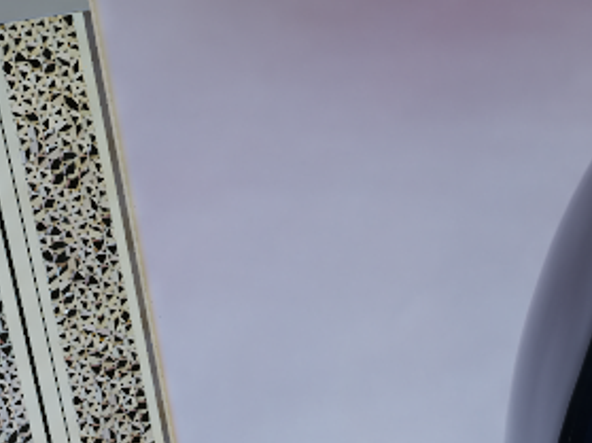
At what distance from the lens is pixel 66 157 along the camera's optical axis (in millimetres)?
462

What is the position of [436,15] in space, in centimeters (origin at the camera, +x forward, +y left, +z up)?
(29.7, -3.2, 4.7)

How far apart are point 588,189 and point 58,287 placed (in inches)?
13.10

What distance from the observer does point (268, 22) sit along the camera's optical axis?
28.9cm

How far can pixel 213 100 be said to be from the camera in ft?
0.954

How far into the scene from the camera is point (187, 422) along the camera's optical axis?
1.014 feet

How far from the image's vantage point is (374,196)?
305 mm

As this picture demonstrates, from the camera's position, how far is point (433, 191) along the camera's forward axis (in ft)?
1.009

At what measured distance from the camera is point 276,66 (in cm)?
29.2

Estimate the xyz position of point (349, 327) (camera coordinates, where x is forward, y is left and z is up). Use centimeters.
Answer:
(31.2, -1.3, -2.5)

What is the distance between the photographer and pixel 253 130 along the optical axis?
294mm

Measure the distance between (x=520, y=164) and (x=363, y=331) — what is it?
55 millimetres

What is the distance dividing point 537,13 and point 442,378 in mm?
91

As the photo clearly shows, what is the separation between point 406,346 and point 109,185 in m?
0.179

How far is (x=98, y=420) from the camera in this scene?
48.9 centimetres

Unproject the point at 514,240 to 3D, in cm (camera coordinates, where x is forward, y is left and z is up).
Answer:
(31.5, -5.3, -0.5)
